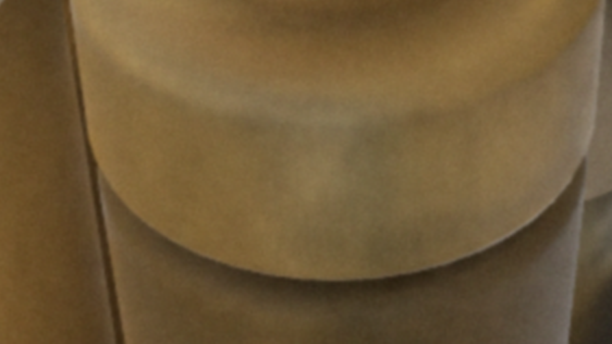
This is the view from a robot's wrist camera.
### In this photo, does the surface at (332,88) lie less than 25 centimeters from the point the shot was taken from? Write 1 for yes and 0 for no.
1

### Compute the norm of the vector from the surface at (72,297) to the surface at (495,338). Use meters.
0.10 meters.

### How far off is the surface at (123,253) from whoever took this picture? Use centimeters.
18 centimeters.

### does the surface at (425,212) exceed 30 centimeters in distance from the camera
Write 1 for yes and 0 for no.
0

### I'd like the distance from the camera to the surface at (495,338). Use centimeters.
17 centimeters.

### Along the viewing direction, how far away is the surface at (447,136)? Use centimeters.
15 centimeters.

